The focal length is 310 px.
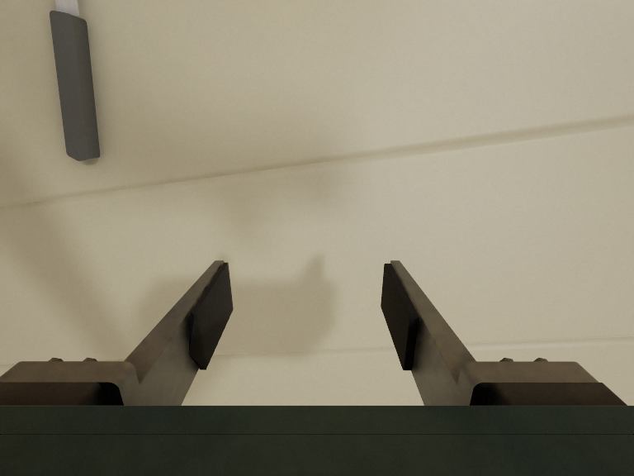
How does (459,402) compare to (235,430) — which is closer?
(235,430)

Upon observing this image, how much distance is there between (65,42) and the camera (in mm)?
209

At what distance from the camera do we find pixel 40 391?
0.062 m

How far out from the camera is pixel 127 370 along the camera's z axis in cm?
6.9

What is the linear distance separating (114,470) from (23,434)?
0.063ft

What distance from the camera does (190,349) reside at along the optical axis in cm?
9.9

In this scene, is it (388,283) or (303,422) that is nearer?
(303,422)

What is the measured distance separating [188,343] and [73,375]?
1.42 inches

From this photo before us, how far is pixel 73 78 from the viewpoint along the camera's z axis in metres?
0.218

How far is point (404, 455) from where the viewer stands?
47mm

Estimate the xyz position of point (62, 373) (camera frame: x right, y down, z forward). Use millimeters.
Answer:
(-55, 29, 67)

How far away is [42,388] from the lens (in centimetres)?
6.3

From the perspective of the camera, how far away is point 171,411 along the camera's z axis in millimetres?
54

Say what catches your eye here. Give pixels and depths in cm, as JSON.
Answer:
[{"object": "knife", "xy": [74, 117], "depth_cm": 22.8}]

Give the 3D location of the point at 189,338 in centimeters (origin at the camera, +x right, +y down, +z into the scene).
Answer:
(-4.2, 3.3, 10.1)

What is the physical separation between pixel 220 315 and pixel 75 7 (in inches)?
9.27

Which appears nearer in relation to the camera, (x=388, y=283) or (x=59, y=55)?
(x=388, y=283)

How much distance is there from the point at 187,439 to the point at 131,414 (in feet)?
0.041
